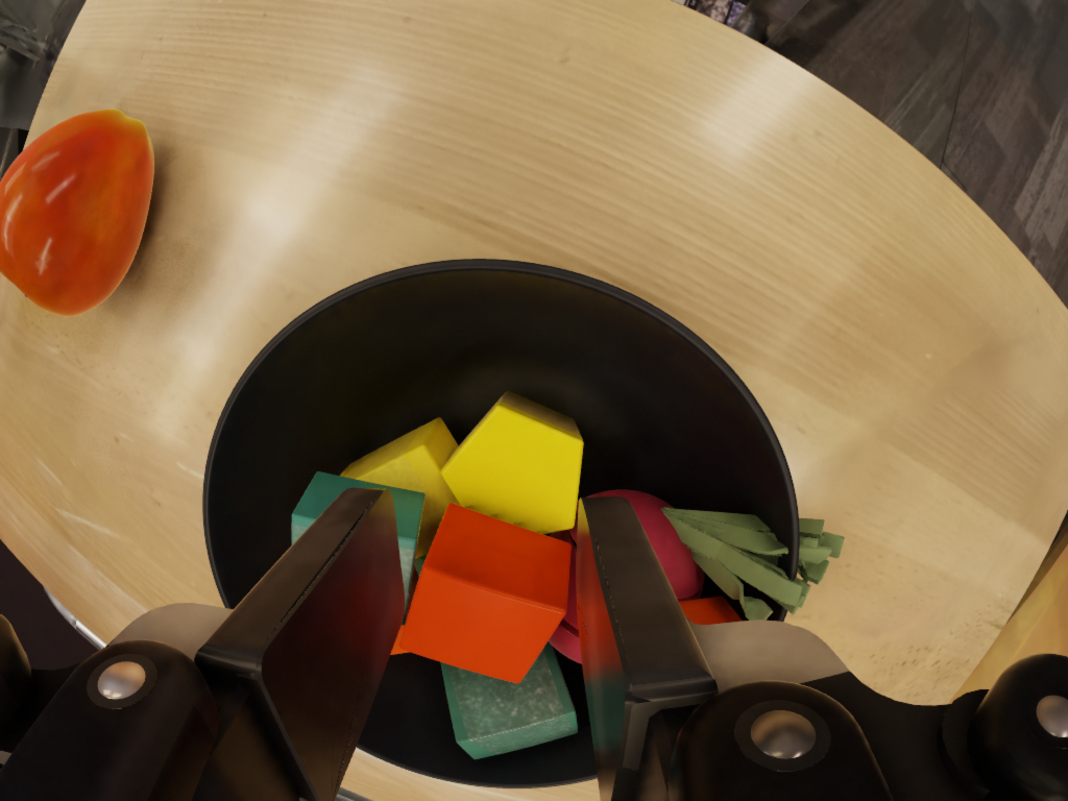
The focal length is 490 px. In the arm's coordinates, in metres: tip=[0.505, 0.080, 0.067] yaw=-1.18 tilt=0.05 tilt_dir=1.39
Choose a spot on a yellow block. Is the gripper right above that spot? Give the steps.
Yellow block: pixel (523, 450)
Where the gripper would land: (519, 433)
Gap right in the picture ≈ 0.000 m
Gap up in the picture ≈ -0.004 m
Picture right, in the arm's axes = (cos(yaw), sin(yaw)) = (cos(-1.18), sin(-1.18)) = (0.381, -0.925)
Picture up, in the arm's axes = (-sin(yaw), cos(yaw)) = (0.925, 0.381)
Move = gap right × picture right + gap up × picture up = 0.000 × (0.381, -0.925) + (-0.004) × (0.925, 0.381) = (-0.004, -0.002) m
Goal = tip + move = (0.505, 0.080) + (-0.004, -0.002) = (0.501, 0.078) m
Distance to move = √((-0.004)² + (-0.002)²) = 0.004 m
Lined up (within 0.02 m)? 0.004 < 0.02, so yes
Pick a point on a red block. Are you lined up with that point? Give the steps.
Red block: pixel (467, 610)
Where the gripper would land: (519, 433)
Gap right in the picture ≈ -0.011 m
Gap up in the picture ≈ -0.037 m
Picture right, in the arm's axes = (cos(yaw), sin(yaw)) = (cos(-1.18), sin(-1.18)) = (0.381, -0.925)
Picture up, in the arm's axes = (-sin(yaw), cos(yaw)) = (0.925, 0.381)
Move = gap right × picture right + gap up × picture up = -0.011 × (0.381, -0.925) + (-0.037) × (0.925, 0.381) = (-0.038, -0.004) m
Goal = tip + move = (0.505, 0.080) + (-0.038, -0.004) = (0.467, 0.076) m
Distance to move = √((-0.038)² + (-0.004)²) = 0.038 m
Lined up (within 0.02 m)? 0.038 ≥ 0.02, so no
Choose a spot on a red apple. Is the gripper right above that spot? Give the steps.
Red apple: pixel (74, 252)
Where the gripper would land: (519, 433)
Gap right in the picture ≈ -0.162 m
Gap up in the picture ≈ 0.064 m
Picture right, in the arm's axes = (cos(yaw), sin(yaw)) = (cos(-1.18), sin(-1.18)) = (0.381, -0.925)
Picture up, in the arm's axes = (-sin(yaw), cos(yaw)) = (0.925, 0.381)
Move = gap right × picture right + gap up × picture up = -0.162 × (0.381, -0.925) + 0.064 × (0.925, 0.381) = (-0.003, 0.174) m
Goal = tip + move = (0.505, 0.080) + (-0.003, 0.174) = (0.502, 0.254) m
Distance to move = √((-0.003)² + 0.174²) = 0.174 m
Lined up (within 0.02 m)? 0.174 ≥ 0.02, so no
